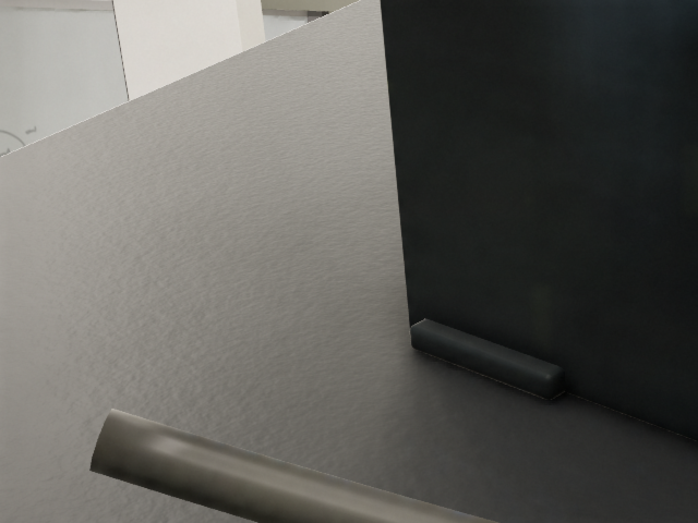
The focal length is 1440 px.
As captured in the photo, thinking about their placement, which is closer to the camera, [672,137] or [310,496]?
[310,496]

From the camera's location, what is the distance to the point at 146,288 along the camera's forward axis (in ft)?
1.181

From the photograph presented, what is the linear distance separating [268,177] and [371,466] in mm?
170

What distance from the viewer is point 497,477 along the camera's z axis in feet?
0.866

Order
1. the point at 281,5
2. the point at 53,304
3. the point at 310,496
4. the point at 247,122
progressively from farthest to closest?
the point at 281,5 → the point at 247,122 → the point at 53,304 → the point at 310,496

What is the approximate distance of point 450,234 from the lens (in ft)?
0.978

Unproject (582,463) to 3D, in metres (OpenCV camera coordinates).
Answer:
(0.043, 0.037, 0.265)

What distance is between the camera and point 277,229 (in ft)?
1.272

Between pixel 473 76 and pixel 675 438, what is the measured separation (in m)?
0.079

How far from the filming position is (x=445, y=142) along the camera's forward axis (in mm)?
290

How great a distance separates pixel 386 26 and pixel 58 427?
107 millimetres

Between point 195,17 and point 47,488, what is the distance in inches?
46.56

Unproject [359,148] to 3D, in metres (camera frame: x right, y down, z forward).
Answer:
(0.003, -0.035, 0.443)

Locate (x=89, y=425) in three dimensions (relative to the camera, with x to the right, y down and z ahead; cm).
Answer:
(-5.4, 3.4, 29.8)

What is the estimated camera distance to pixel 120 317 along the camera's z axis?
345 millimetres

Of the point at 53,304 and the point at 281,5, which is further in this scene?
the point at 281,5

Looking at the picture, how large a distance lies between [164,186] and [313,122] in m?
0.066

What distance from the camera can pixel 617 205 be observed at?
0.858ft

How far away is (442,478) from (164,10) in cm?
122.2

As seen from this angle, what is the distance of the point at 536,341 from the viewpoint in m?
0.290

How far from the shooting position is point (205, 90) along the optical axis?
0.519 m

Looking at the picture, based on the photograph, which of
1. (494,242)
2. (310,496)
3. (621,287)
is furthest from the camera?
(494,242)

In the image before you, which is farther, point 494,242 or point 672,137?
point 494,242
